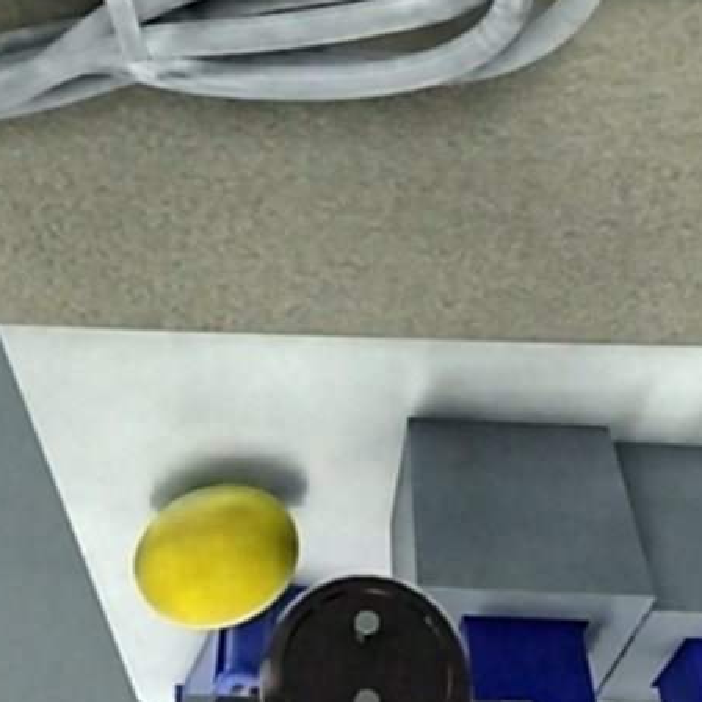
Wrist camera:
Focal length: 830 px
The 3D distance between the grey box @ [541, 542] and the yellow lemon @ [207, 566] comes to 14 centimetres.
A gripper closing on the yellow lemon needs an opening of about 8 centimetres.
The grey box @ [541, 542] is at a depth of 33 centimetres.
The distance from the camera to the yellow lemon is 36 centimetres.
